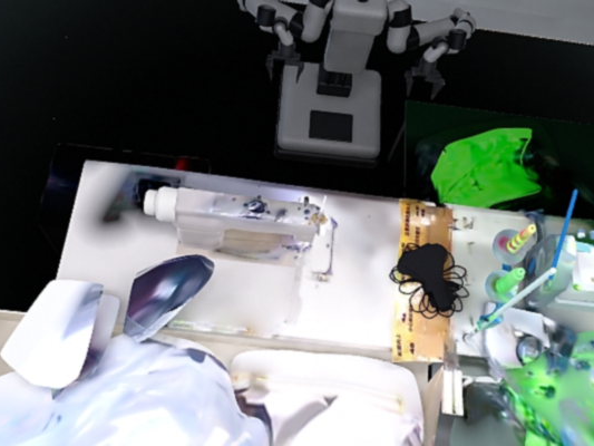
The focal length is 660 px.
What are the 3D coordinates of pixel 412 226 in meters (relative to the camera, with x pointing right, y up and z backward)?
(0.397, -0.013, -2.255)

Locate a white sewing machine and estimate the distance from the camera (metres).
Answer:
[253, 239], 2.183 metres

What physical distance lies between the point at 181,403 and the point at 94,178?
2.632 feet

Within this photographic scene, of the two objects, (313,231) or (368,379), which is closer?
(313,231)

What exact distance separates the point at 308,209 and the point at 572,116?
6.895 ft

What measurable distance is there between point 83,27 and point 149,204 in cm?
179.9

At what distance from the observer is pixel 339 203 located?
7.446 feet

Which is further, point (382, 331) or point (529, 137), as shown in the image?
point (529, 137)

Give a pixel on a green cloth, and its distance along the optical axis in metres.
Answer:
[474,178], 2.586 metres

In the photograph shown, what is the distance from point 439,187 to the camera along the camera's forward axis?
257.5 centimetres

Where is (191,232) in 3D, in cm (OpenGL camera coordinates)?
(-32.7, -2.9, -204.9)

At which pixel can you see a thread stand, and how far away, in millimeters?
(492, 322), 1957 millimeters

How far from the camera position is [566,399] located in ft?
6.680

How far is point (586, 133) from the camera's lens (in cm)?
285.7

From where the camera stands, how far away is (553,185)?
2.692 m

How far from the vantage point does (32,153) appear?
3.043 metres

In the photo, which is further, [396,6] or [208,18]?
[208,18]

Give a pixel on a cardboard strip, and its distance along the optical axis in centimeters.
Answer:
(415, 342), 209.1 centimeters

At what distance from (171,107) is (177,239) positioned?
4.080 ft

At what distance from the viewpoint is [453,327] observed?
7.008 feet

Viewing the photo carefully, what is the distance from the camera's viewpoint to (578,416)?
6.606ft
